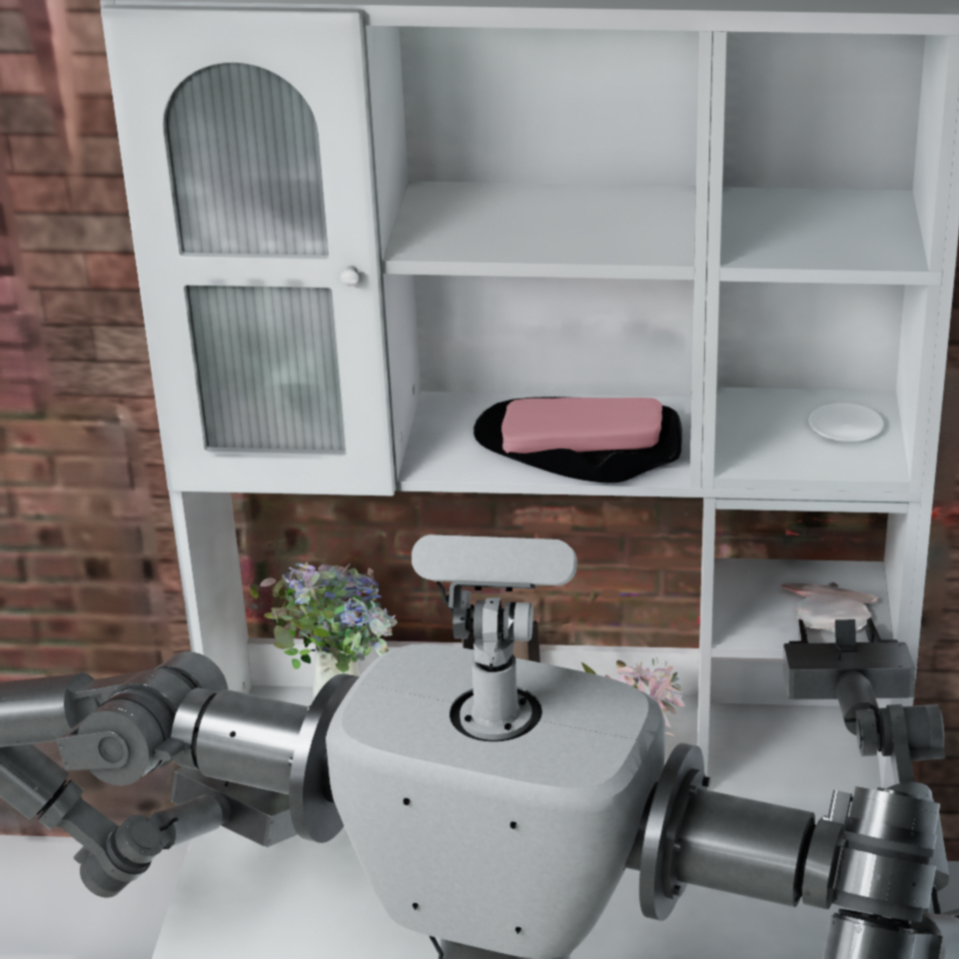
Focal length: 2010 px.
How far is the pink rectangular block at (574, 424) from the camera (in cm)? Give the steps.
Real span: about 21.4 cm
Endpoints: (501, 426), (661, 423)
Span in the image = sqrt((661 - 501)^2 + (426 - 423)^2) = 160 px
Distance = focal length * real span / span in the image = 2010 * 21.4 / 160 = 268.8 cm
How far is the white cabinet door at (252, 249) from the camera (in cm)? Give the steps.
Real span: about 30.0 cm
Endpoints: (135, 258), (377, 241)
Span in the image = sqrt((377 - 135)^2 + (258 - 241)^2) = 243 px
Distance = focal length * real span / span in the image = 2010 * 30.0 / 243 = 248.1 cm
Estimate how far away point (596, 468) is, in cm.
261.9
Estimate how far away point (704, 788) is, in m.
2.036
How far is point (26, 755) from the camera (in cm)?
239.8
